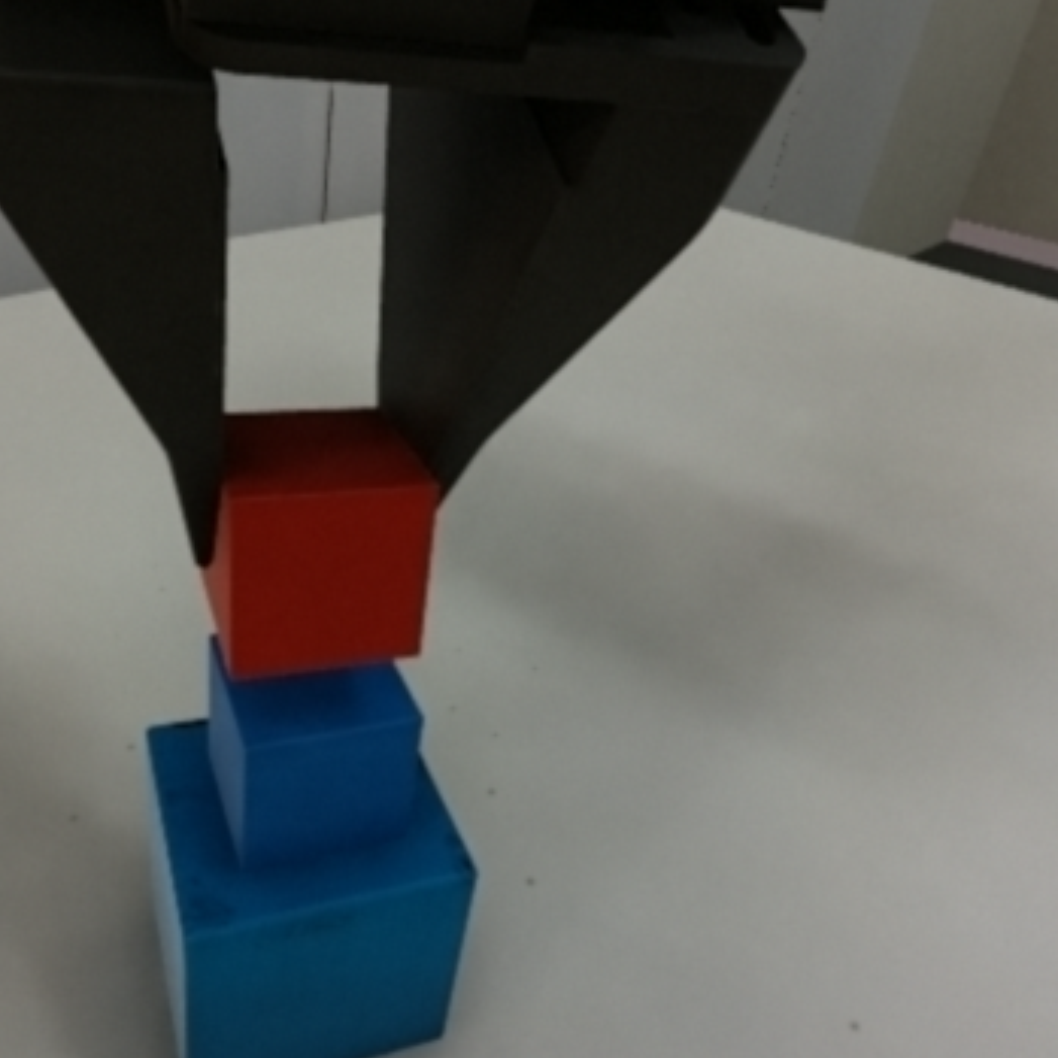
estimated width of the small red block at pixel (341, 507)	3.0 centimeters.
